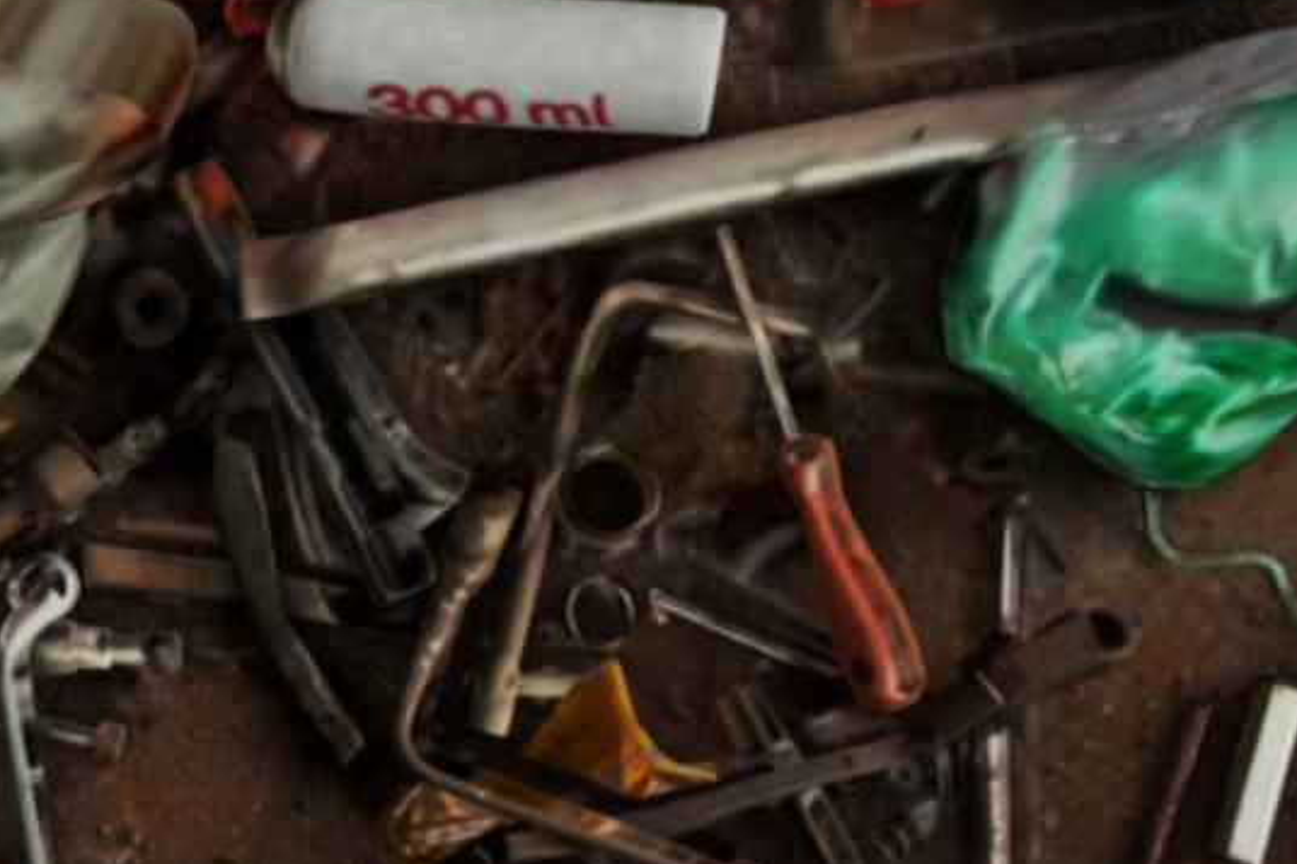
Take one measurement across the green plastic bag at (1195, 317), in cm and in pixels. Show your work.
Actual size: about 13.9 cm
Edge pixels: (1162, 124), (1224, 476)
Size in pixels = sqrt((1224 - 1162)^2 + (476 - 124)^2) = 357 px
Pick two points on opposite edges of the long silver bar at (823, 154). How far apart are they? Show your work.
Actual size: about 2.9 cm
Edge pixels: (817, 121), (832, 193)
Size in pixels = sqrt((832 - 817)^2 + (193 - 121)^2) = 74 px
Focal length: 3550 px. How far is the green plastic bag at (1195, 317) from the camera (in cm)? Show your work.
Depth = focal length * actual size / size in pixels = 3550 * 13.9 / 357 = 138.2 cm
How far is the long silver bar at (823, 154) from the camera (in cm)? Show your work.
Depth = focal length * actual size / size in pixels = 3550 * 2.9 / 74 = 139.1 cm
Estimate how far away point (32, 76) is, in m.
1.284
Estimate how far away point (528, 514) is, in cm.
136.9
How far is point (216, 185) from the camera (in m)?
1.373
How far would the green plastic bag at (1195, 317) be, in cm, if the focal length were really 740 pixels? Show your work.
Depth = focal length * actual size / size in pixels = 740 * 13.9 / 357 = 28.8 cm
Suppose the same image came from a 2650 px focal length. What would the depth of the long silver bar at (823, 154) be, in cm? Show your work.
Depth = focal length * actual size / size in pixels = 2650 * 2.9 / 74 = 103.9 cm
